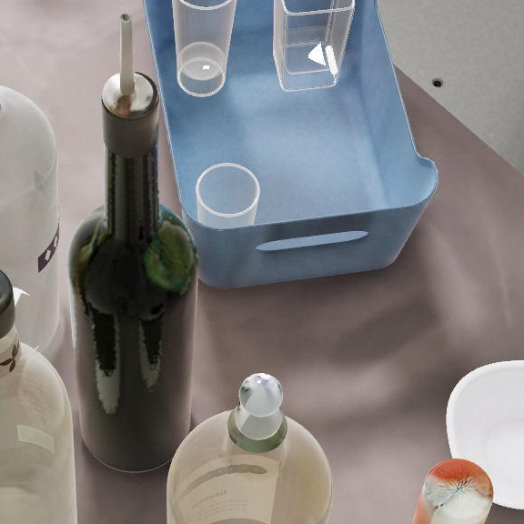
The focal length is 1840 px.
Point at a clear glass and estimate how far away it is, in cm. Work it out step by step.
Pixel: (193, 24)
Edges: (175, 48), (229, 48)
Apparent size = 229 - 175 = 54 px
Real size ≈ 3.6 cm
Distance from the camera = focal length · real size / apparent size = 1840 · 3.6 / 54 = 122.7 cm
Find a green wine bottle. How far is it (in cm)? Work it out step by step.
Pixel: (153, 376)
Edges: (70, 307), (196, 307)
Apparent size = 196 - 70 = 126 px
Real size ≈ 6.8 cm
Distance from the camera = focal length · real size / apparent size = 1840 · 6.8 / 126 = 99.3 cm
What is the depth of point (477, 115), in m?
1.957
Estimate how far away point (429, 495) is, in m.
0.802
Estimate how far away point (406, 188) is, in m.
1.207
